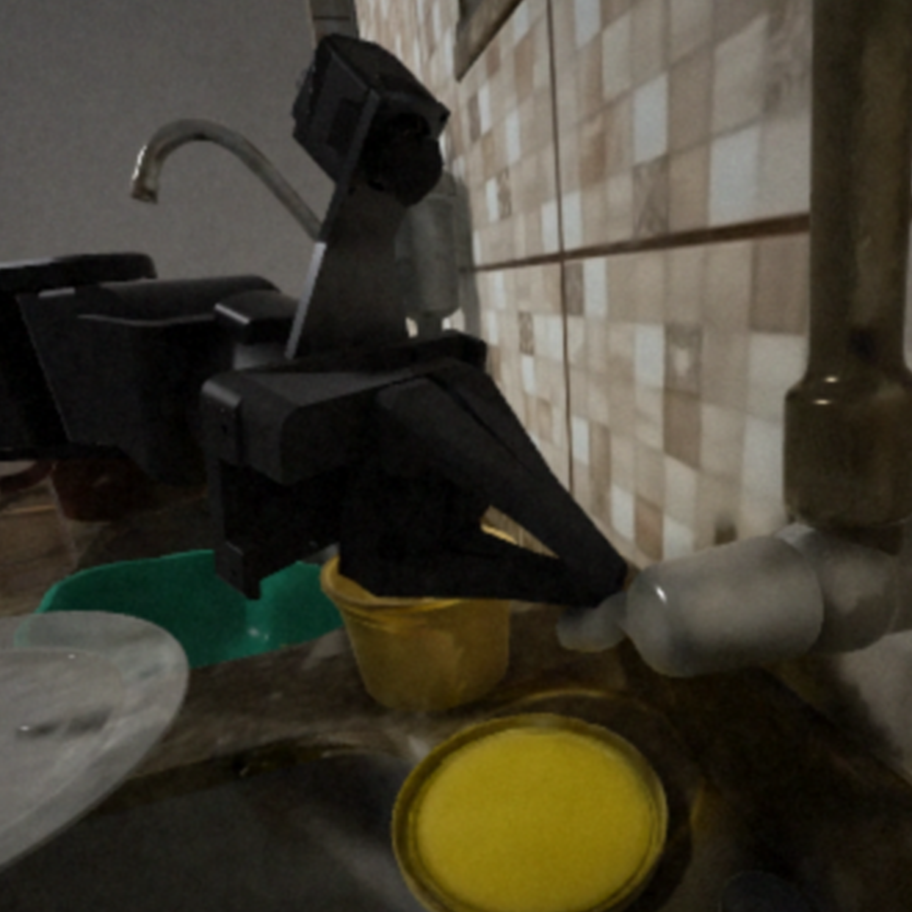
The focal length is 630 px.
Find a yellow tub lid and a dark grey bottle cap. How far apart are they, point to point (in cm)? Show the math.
Yellow tub lid: at (540, 783), depth ≈ 29.0 cm
Dark grey bottle cap: at (753, 902), depth ≈ 22.4 cm
Gap across the image ≈ 7.6 cm
Depth gap = 29.0 - 22.4 = 6.6 cm
Total distance = sqrt(gap across the image^2 + depth gap^2) = sqrt(7.6^2 + 6.6^2) = 10.1 cm
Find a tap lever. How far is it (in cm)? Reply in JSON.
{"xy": [601, 637], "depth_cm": 16.1}
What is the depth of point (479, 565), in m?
0.187
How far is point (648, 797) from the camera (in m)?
0.277
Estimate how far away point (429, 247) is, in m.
0.532
